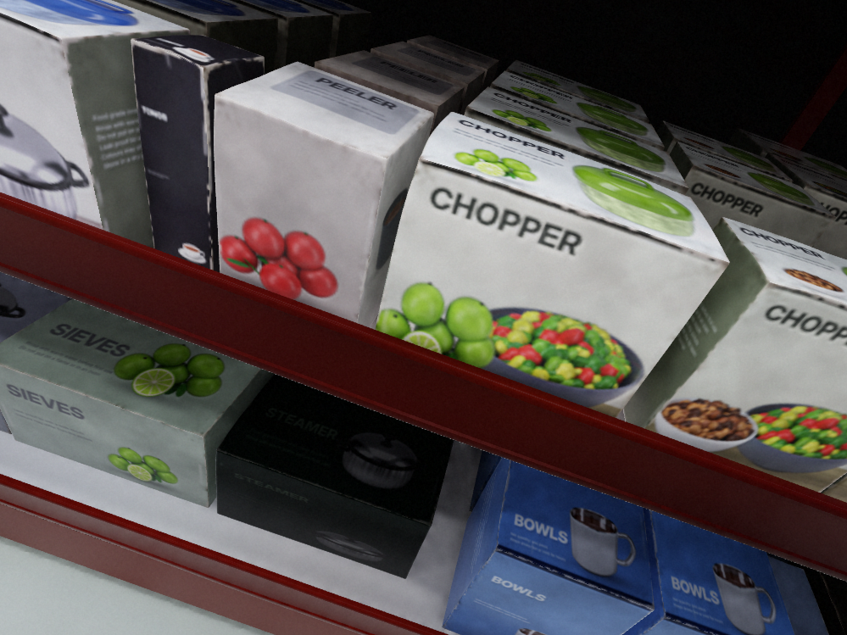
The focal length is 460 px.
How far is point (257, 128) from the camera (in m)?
0.179
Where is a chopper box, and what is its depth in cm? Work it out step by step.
Position in the image: (503, 274)
Edge pixels: (402, 214), (688, 319)
Span in the image = sqrt((688 - 402)^2 + (319 - 214)^2) = 305 px
True span: about 12.4 cm
Depth = focal length * true span / span in the image = 460 * 12.4 / 305 = 18.7 cm
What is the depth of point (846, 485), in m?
0.243
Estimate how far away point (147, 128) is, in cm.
21.0
